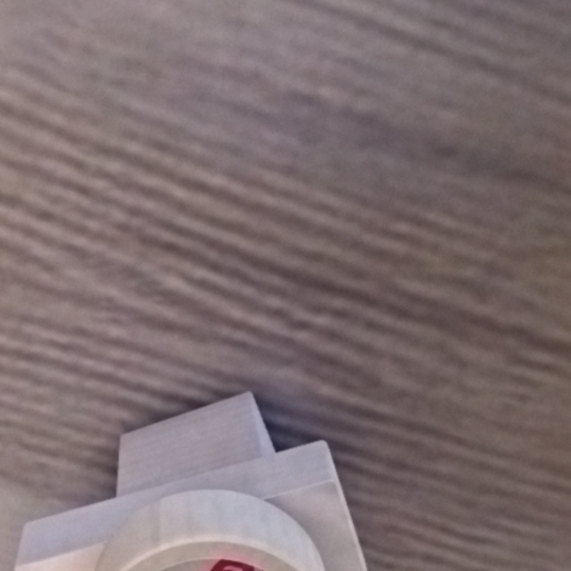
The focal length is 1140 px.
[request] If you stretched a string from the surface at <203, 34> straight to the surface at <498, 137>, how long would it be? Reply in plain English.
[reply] They're about 6.3 centimetres apart.
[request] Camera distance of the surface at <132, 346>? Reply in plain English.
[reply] It's about 24.2 centimetres away.
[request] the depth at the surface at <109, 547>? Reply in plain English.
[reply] 20.0 centimetres.
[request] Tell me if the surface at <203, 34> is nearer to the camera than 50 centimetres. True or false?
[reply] true
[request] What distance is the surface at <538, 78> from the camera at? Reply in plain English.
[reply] Roughly 22.9 centimetres from the viewpoint.
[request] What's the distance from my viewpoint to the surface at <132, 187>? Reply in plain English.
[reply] About 22.9 centimetres from the camera.
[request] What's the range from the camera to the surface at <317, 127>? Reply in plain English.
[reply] It's about 22.8 centimetres away.
